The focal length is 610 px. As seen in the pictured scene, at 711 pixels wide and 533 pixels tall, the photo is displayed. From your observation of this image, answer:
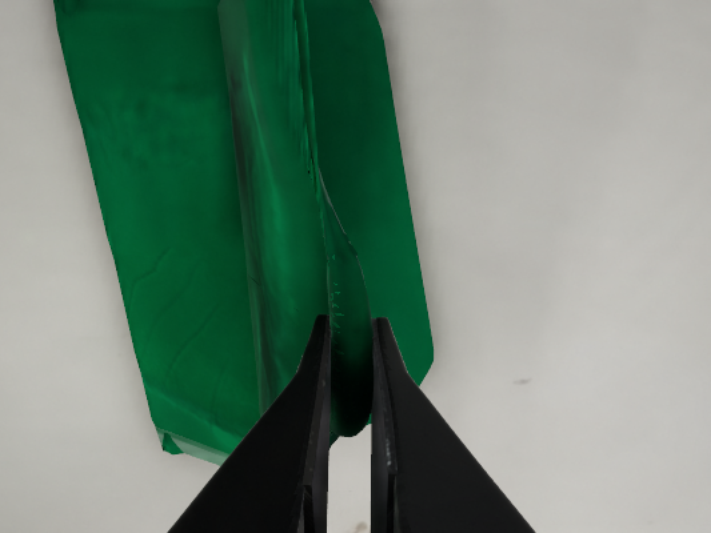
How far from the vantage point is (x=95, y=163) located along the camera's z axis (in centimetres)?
20.3

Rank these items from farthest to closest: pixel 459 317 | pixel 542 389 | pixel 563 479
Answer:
pixel 563 479 → pixel 542 389 → pixel 459 317

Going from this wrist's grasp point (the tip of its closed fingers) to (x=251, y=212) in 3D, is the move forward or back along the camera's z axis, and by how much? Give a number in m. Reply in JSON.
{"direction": "forward", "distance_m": 0.023}

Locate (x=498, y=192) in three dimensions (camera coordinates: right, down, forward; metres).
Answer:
(0.056, -0.029, 0.239)

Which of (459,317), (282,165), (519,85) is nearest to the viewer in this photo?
(282,165)

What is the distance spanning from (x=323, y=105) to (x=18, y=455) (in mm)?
190

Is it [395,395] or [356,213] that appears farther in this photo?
[356,213]

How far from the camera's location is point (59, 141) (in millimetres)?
207

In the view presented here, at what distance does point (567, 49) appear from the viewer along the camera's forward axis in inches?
8.68

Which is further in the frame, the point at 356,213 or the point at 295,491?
the point at 356,213

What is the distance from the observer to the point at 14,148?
0.676ft

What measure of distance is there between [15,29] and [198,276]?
95 mm

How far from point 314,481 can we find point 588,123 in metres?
0.187

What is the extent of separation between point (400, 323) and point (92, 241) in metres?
0.120

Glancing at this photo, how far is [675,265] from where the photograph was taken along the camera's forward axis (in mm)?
265

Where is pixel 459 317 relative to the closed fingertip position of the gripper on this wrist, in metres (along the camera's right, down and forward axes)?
(0.045, -0.002, 0.108)

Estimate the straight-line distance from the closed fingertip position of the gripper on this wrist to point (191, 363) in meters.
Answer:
0.090

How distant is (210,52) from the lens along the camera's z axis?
172 mm

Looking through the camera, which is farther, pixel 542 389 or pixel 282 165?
pixel 542 389

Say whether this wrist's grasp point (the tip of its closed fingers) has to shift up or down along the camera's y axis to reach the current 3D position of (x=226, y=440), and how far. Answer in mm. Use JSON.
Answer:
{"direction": "down", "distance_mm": 40}

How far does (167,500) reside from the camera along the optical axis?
0.274 m

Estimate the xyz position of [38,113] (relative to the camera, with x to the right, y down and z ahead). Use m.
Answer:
(-0.105, -0.050, 0.203)

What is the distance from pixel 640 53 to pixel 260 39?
157mm

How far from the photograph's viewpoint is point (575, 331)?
0.888ft

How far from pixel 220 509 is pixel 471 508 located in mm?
37

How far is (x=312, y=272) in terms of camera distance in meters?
0.156

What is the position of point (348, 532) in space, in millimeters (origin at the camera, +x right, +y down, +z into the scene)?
(-3, 130, 299)
